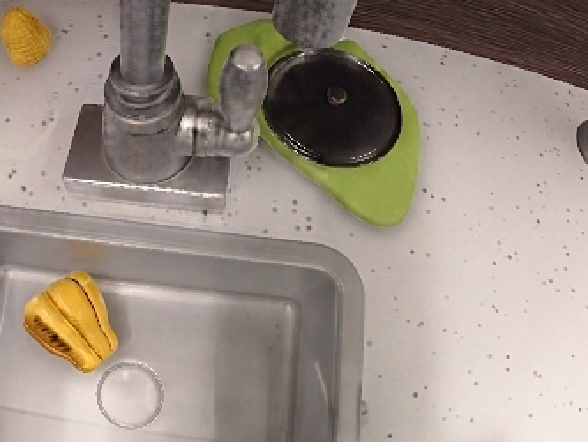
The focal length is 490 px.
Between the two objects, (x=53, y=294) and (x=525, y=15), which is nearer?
(x=53, y=294)

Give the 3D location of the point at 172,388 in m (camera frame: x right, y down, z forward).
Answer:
(-0.077, 0.106, 0.293)

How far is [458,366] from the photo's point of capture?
0.264 meters

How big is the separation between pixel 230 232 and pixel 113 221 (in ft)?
0.209

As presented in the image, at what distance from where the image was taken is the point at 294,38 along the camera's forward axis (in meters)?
0.116

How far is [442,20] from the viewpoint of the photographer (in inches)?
12.90

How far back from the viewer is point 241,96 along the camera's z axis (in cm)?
20.4

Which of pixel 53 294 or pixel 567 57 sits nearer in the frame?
pixel 53 294

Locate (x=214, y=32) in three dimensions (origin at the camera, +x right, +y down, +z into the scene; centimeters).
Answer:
(-5.3, -12.9, 31.6)

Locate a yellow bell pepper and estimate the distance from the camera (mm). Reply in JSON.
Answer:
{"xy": [62, 317], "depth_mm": 252}

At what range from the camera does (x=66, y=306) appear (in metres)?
0.251

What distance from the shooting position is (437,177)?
0.307 metres

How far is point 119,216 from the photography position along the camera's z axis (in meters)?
0.257

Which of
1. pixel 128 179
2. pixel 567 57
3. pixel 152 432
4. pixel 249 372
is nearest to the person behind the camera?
pixel 128 179

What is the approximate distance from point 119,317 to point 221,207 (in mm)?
109

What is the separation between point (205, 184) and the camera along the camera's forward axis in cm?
25.7

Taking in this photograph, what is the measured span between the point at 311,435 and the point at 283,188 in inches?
5.62

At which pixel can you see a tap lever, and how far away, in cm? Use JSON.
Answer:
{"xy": [242, 83], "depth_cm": 19.8}

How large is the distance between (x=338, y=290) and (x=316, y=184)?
0.210 feet

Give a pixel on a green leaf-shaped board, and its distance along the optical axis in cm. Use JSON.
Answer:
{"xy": [373, 193], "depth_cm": 28.4}
